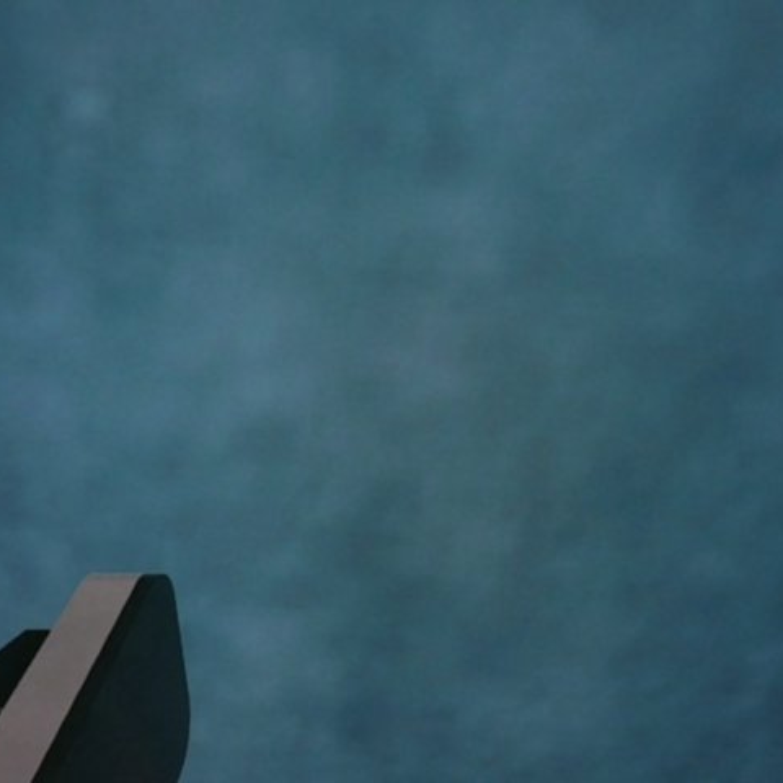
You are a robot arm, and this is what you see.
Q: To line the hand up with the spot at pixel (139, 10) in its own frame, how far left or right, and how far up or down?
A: To center the spot at pixel (139, 10) on the tool axis, the gripper moves 5.7 cm to the left and 5.3 cm up.
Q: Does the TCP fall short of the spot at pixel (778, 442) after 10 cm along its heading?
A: no
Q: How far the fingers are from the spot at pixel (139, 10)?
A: Measured at the fingertips, my distance to the spot at pixel (139, 10) is 11.3 cm.
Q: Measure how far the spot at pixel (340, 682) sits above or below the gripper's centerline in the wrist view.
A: In the end effector frame, the vertical misalignment between the approach axis and the spot at pixel (340, 682) is 7.2 cm down.
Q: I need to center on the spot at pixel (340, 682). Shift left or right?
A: In this image, the spot at pixel (340, 682) sits on the gripper's left.
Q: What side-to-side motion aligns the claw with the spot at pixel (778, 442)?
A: The lateral move that lines the hand up with the spot at pixel (778, 442) is 4.7 cm to the right.
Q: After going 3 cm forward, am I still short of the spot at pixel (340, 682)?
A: yes
